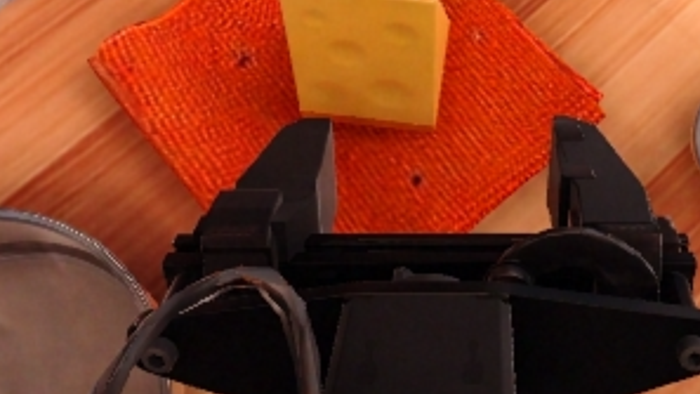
Tell the distance of the fingers tips to the yellow cheese located at (354, 60). No need to be exact. Don't use digits.

four centimetres

Given the gripper's current pointing direction, how far ahead of the fingertips is point (163, 185)? No need to be exact. Don't use digits.

three centimetres

Please state the horizontal and vertical adjustment that aligns the gripper's axis with point (163, 185). No need to be exact. Don't use digits.

left by eight centimetres, down by three centimetres

